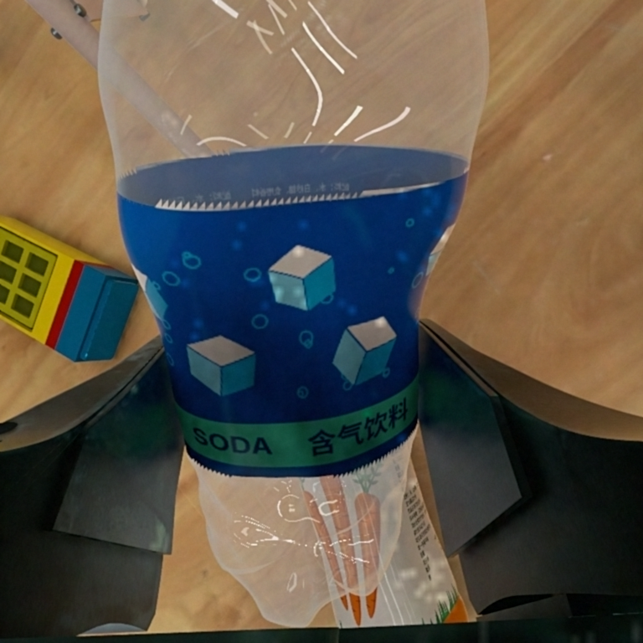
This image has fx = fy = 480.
Input: How far off is the surface at (77, 374) from whoever took this picture in cm? Answer in a sentence.
Output: The surface at (77, 374) sits 36.3 cm from the camera.
Input: Could you estimate how far the surface at (525, 56) is from the camera in cm? Answer in a sentence.
Output: The picture puts the surface at (525, 56) at a depth of 26.6 cm.
Input: Which of the surface at (522, 626) and the surface at (574, 43) is at the front, depth-wise? Answer in a sentence.
Output: Between the surface at (522, 626) and the surface at (574, 43), the one closer to the camera is the surface at (522, 626).
Input: For this image, determine the depth of the clear bottle at (218, 110). (Unit: cm) Answer in a sentence.
Output: The depth at the clear bottle at (218, 110) is 6.6 cm.
Input: Compute the norm of the vector from the surface at (74, 610) to the surface at (574, 43). (Unit: cm) Answer in a sentence.
Output: Taking depth into account, the surface at (74, 610) and the surface at (574, 43) are 32.0 cm apart.
Input: Which one is closer up, the surface at (525, 90) or the surface at (74, 610)? Answer in a sentence.
Output: Between the surface at (525, 90) and the surface at (74, 610), the lens is nearest to the surface at (74, 610).
Input: At what distance from the camera does the surface at (65, 543) appear in cm? Answer in a sentence.
Output: The camera sees the surface at (65, 543) at a depth of 7.3 cm.
Input: what is distance between the clear bottle at (218, 110) and the surface at (525, 56)
(Unit: cm) Answer in a sentence.
Output: The vector from the clear bottle at (218, 110) to the surface at (525, 56) has a length of 26.5 cm.
